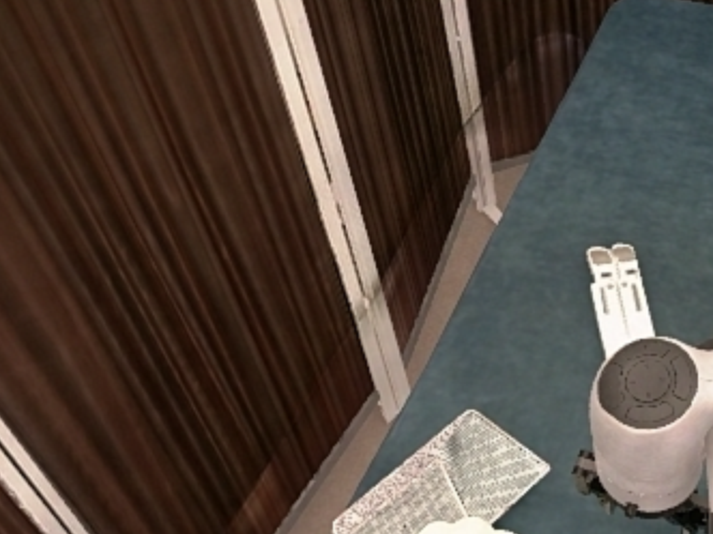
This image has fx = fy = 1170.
From where this photo was taken, how far away is the white wire mesh stand at x=357, y=528?
1.28 metres.
what is distance of the white folded laptop stand at x=615, y=269 to the camera
1.43 metres.
Please give distance of the white wire mesh stand at x=357, y=528 from the white folded laptop stand at x=615, y=269.
0.45 metres.
Is the point at x=331, y=73 or is the point at x=91, y=39 the farther one from the camera?
The point at x=331, y=73.
How big is the depth gap between the point at x=237, y=354 and the point at x=48, y=209?
0.40 metres.
Estimate the true distance between the point at x=456, y=344 and the point at x=48, y=209.
0.50 metres.
